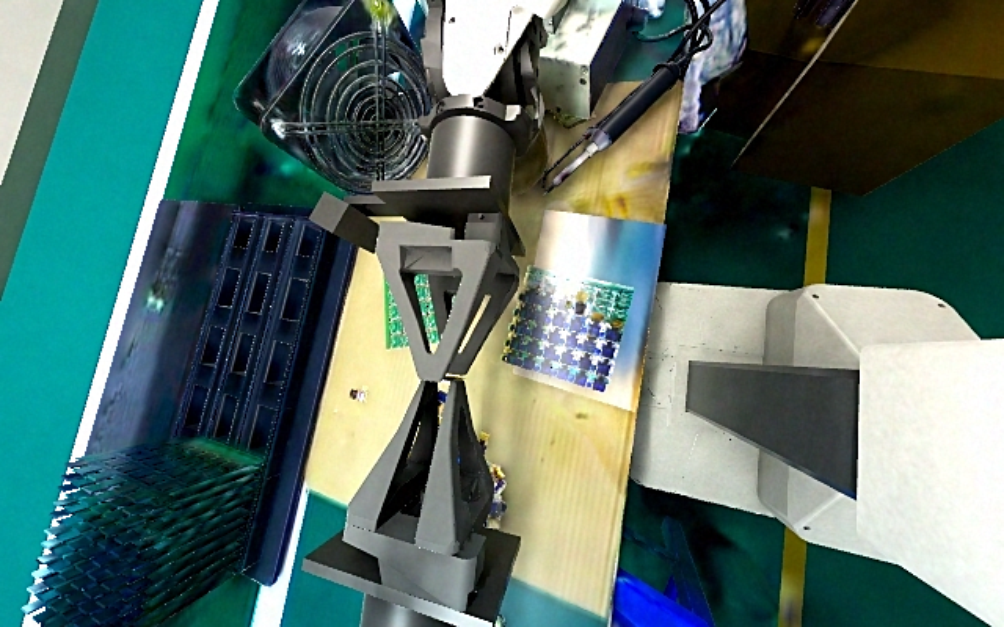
The black handled soldering iron near (664, 74) has a depth from the camera of 0.310 m.
The dark rectangular tray near (286, 301) has a depth from the camera of 0.387 m.
The circuit board panel near (606, 359) has a depth from the camera of 0.305 m.
The flat rectangular sheet near (629, 267) has a depth from the camera of 0.314 m.
Width-wise, the circuit board panel near (606, 359) comes in at 0.115 m.
Measured point to point, the black handled soldering iron near (664, 74) and the circuit board panel near (606, 359) are 0.300 m apart.
